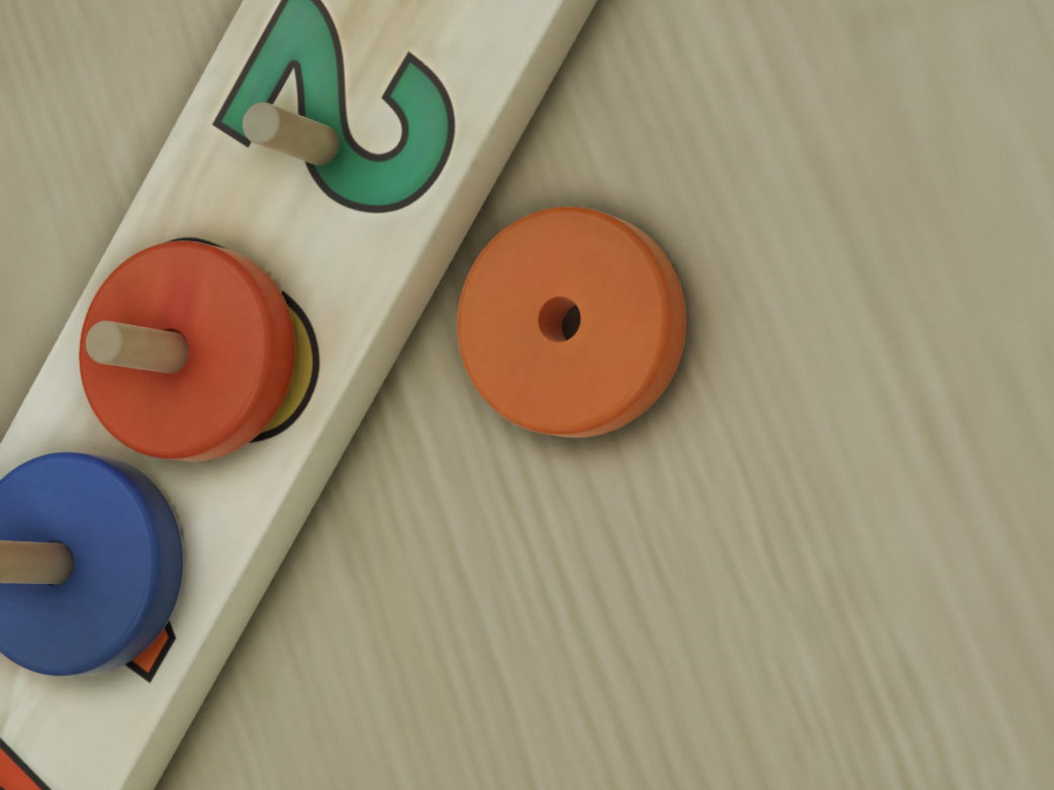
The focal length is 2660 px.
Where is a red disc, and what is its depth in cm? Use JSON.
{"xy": [162, 282], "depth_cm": 44.2}
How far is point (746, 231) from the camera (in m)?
0.432
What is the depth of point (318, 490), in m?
0.452
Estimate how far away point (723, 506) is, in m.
0.429
